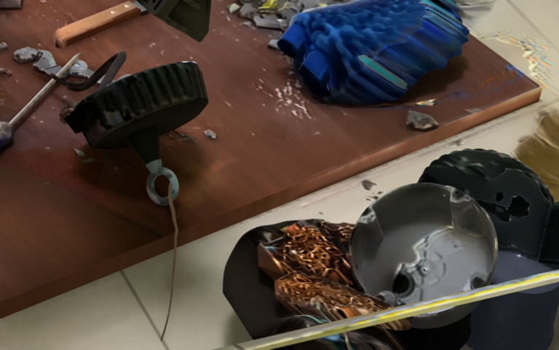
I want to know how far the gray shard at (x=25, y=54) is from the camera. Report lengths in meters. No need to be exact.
1.7 meters

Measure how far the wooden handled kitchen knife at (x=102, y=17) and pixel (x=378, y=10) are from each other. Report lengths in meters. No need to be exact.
0.3 meters

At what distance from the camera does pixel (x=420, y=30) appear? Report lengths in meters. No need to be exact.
1.7 meters

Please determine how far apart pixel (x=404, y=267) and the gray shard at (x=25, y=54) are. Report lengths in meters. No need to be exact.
0.5 meters

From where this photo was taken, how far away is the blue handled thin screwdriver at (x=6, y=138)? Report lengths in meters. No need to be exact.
1.6 meters

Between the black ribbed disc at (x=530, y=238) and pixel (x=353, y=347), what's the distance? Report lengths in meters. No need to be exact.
0.2 meters

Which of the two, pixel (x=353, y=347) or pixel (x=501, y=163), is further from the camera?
pixel (x=501, y=163)

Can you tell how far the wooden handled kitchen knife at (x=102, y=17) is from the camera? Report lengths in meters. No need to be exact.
1.8 meters

